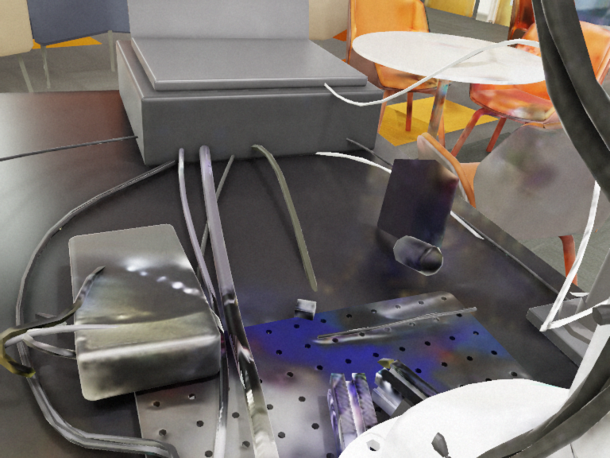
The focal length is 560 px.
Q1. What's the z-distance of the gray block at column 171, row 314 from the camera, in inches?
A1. roughly 17 inches

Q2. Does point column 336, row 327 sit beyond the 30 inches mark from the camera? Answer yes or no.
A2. no

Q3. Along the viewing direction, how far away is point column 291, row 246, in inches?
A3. roughly 24 inches

